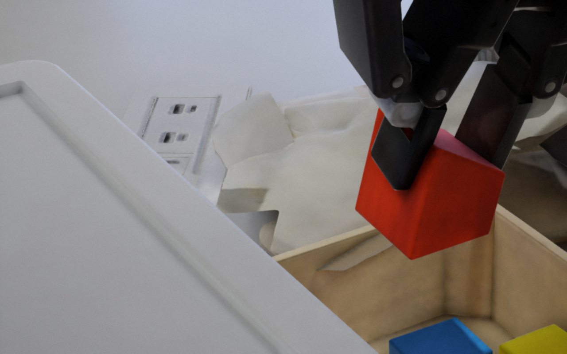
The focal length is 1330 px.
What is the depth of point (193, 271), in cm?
45.5
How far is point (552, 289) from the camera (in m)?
0.56
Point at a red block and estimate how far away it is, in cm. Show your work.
Position in the image: (431, 211)
Edges: (362, 174), (495, 211)
Apparent size = √((495 - 362)² + (211 - 174)²) = 138 px
Physical size ≈ 4.9 cm
Depth = focal length · physical size / apparent size = 1330 · 4.9 / 138 = 47.2 cm
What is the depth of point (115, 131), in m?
0.54
